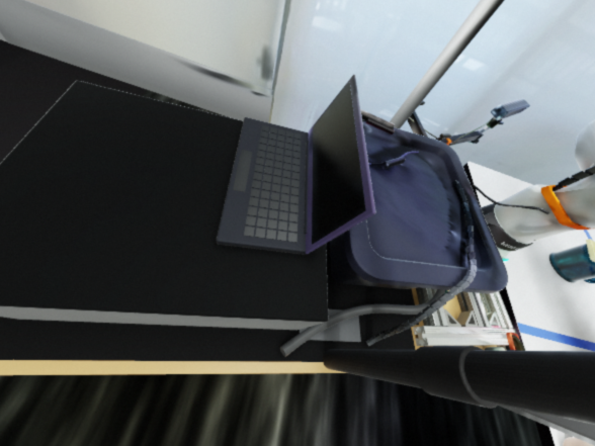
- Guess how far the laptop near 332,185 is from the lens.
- 33.4 cm.
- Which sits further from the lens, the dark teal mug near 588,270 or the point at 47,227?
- The dark teal mug near 588,270.
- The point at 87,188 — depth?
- 32.9 cm.
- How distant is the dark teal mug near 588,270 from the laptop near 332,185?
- 88.5 cm.
